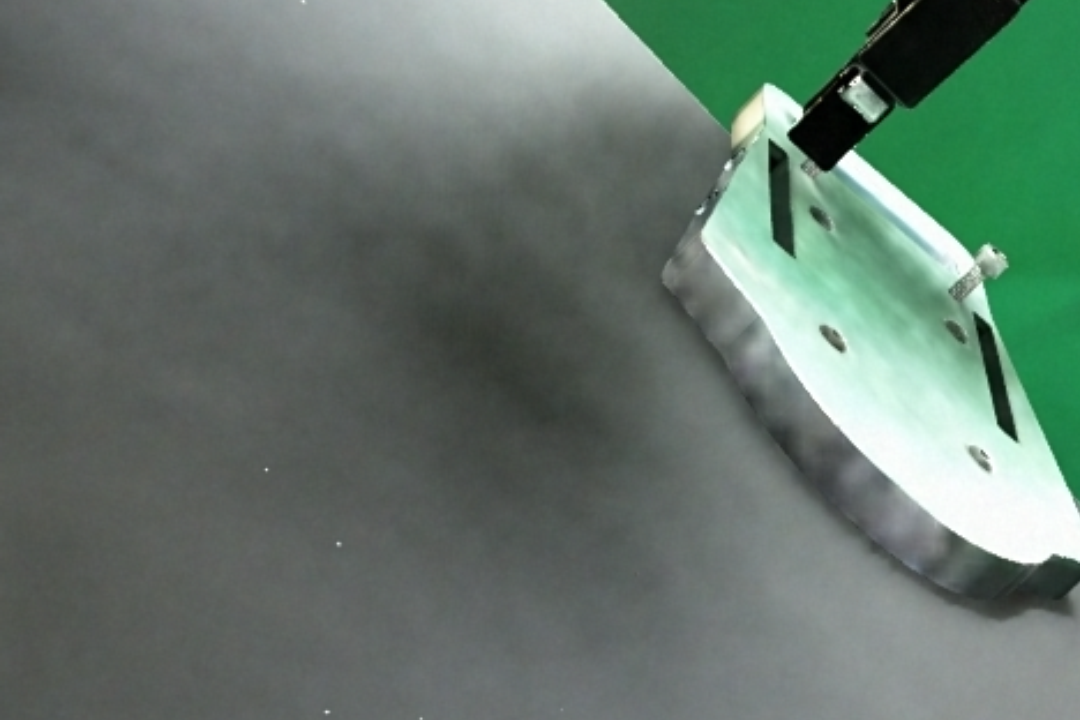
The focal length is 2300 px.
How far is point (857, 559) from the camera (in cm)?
70.9
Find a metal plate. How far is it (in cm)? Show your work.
Pixel: (873, 365)
Edge pixels: (722, 173), (1076, 586)
Size in the image = sqrt((1076 - 722)^2 + (586 - 173)^2) = 544 px
Actual size ≈ 19.0 cm
Distance = focal length * actual size / size in the image = 2300 * 19.0 / 544 = 80.3 cm
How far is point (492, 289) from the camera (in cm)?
65.7
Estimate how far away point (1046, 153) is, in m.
1.140
